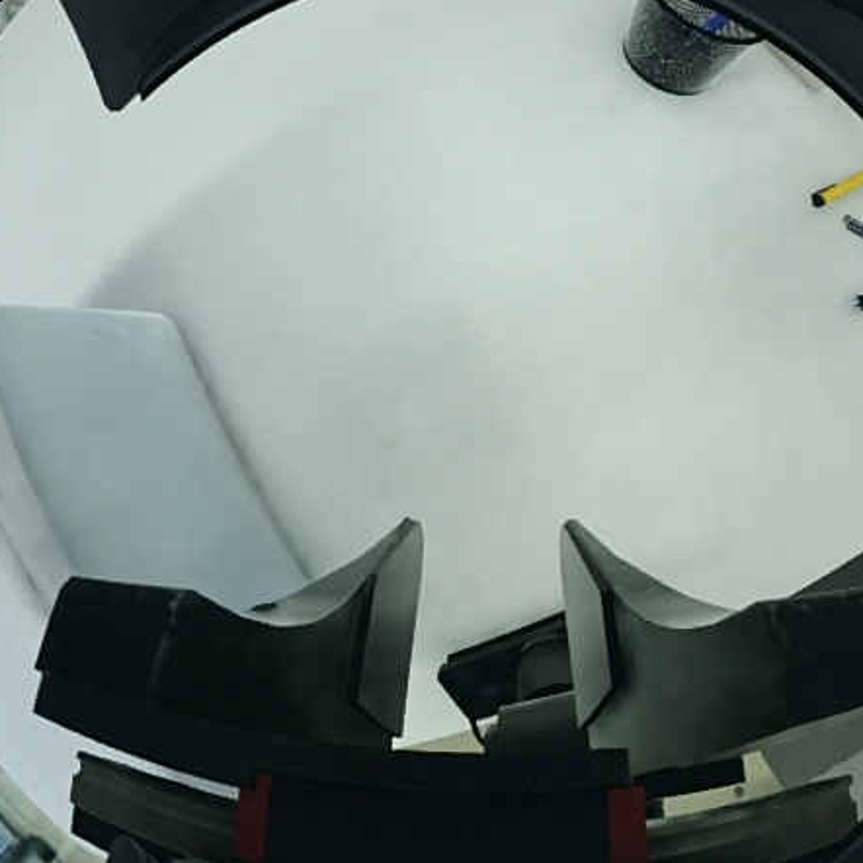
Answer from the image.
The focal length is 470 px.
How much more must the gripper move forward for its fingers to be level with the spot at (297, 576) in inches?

3.4 inches

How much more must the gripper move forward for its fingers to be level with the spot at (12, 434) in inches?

1.0 inches

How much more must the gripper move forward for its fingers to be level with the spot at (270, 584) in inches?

2.3 inches

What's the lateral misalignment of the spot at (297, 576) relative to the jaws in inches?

6.4 inches to the left

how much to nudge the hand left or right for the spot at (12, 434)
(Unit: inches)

9.1 inches to the left

